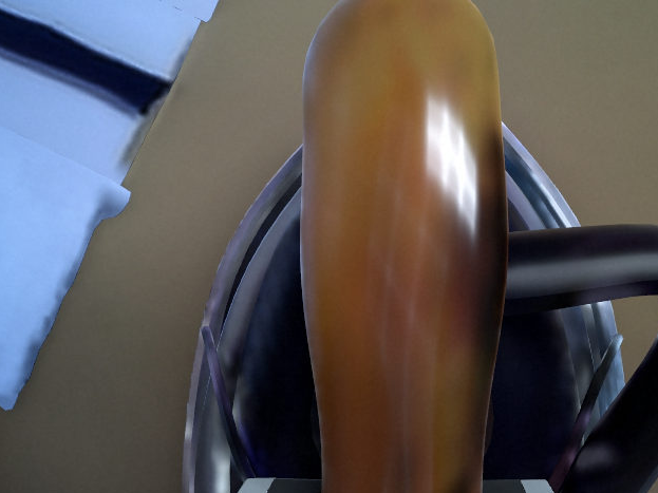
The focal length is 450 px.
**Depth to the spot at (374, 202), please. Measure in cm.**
5.9 cm

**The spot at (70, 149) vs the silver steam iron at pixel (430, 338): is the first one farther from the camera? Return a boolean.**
True

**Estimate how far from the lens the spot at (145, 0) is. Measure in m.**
0.225 m

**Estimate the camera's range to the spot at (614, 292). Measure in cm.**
7.5 cm

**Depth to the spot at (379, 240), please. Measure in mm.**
59 mm

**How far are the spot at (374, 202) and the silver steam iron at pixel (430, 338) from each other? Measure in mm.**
19 mm

